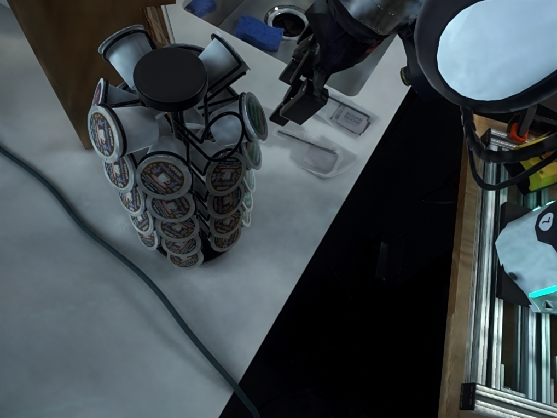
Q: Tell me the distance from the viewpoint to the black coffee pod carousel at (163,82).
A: ~37.6 centimetres
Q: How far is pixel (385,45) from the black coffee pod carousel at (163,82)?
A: ~90.0 centimetres
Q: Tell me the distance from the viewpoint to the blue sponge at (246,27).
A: ~107.2 centimetres
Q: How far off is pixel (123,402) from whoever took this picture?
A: ~57.2 centimetres
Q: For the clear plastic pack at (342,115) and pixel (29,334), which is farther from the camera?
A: the clear plastic pack at (342,115)
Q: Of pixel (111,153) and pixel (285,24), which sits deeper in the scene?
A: pixel (285,24)
